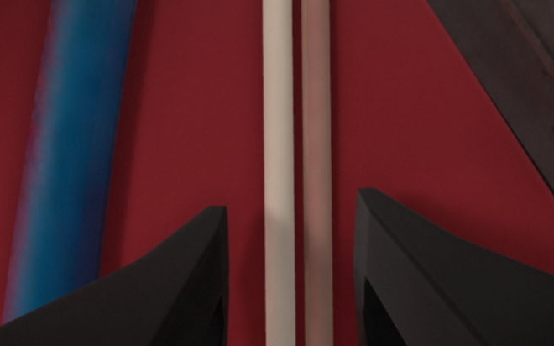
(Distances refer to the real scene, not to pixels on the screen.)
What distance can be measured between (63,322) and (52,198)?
6.4 centimetres

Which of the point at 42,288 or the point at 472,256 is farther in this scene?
the point at 42,288

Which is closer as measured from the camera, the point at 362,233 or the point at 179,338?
the point at 179,338

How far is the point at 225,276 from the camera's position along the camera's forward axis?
4.95 inches

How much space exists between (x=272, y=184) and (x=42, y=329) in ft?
0.231

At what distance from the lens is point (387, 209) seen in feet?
0.360

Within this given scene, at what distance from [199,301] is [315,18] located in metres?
0.061

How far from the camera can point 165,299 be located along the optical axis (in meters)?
0.082

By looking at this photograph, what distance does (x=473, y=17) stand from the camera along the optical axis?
2.393ft

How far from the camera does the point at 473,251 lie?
0.088 m

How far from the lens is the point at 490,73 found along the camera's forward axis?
2.576 ft

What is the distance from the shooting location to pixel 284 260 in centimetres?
14.0

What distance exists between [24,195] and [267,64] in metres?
0.043

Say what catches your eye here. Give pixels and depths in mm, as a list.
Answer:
- long thin wooden stick (279, 303): 140 mm

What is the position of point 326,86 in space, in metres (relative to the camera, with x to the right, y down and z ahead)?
(0.008, -0.014, 0.141)

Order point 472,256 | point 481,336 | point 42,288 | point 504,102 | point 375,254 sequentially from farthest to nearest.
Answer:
point 504,102, point 42,288, point 375,254, point 472,256, point 481,336

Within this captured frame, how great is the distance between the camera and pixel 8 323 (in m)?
0.075

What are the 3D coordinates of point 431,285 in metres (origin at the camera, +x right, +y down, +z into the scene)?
(0.013, 0.010, 0.077)
